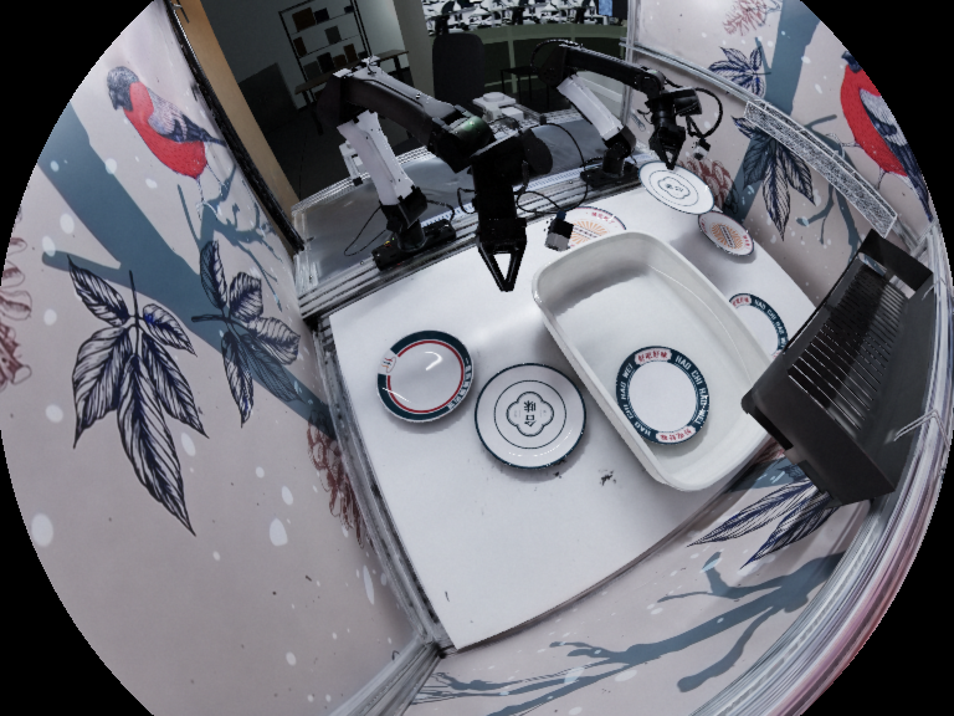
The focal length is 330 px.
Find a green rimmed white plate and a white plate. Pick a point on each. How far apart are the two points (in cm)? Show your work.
Green rimmed white plate: at (654, 400), depth ≈ 50.3 cm
White plate: at (516, 426), depth ≈ 52.1 cm
Gap in the image plane ≈ 23.9 cm
Depth gap = 52.1 - 50.3 = 1.8 cm
Straight-line distance = sqrt(gap in the image plane^2 + depth gap^2) = sqrt(23.9^2 + 1.8^2) = 24.0 cm
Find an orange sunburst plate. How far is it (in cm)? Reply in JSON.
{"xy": [735, 244], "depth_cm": 65.4}
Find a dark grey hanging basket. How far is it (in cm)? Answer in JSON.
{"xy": [836, 451], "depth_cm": 10.2}
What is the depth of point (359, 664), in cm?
25.1
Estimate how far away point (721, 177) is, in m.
0.717
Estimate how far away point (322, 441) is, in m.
0.518
